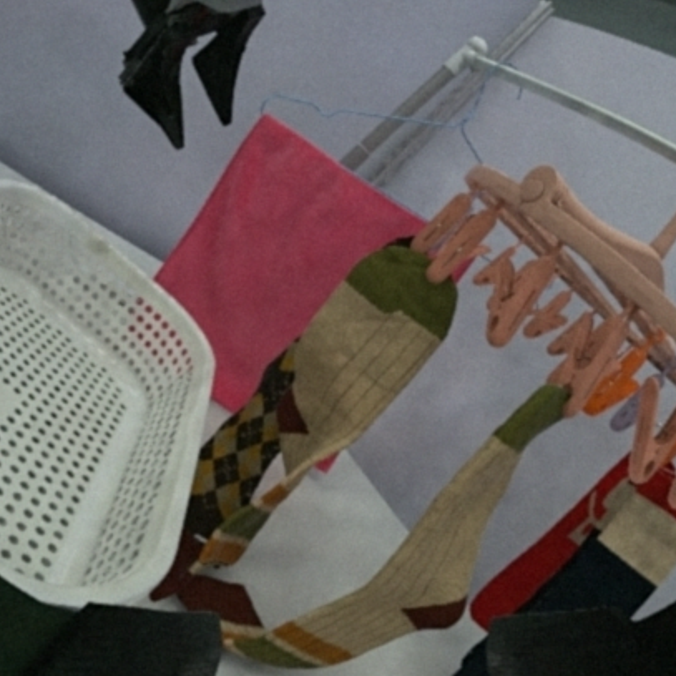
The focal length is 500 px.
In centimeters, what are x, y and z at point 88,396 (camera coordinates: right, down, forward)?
(-20.6, 5.3, 38.1)

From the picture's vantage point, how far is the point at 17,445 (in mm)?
276

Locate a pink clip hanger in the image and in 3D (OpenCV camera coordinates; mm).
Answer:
(540, 230), at (158, -81, 361)

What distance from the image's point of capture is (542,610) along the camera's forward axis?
1.045 ft

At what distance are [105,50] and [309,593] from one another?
694mm

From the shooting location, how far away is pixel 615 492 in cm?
40.6

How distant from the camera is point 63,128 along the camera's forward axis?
597 mm

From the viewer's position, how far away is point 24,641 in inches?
1.52

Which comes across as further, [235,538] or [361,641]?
[235,538]

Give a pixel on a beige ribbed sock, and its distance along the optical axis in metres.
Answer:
(440, 570), 0.256 metres

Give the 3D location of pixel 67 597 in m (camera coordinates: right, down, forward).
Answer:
(-0.095, 0.095, 0.145)

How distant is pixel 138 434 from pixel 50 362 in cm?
9.4

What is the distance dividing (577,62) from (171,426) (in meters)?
0.96

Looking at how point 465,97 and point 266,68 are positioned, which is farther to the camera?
point 465,97

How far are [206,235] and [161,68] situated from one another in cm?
22.1

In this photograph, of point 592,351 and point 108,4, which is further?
point 108,4

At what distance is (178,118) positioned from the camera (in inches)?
14.94

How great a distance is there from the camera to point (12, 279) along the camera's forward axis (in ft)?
1.30

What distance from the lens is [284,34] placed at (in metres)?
0.67
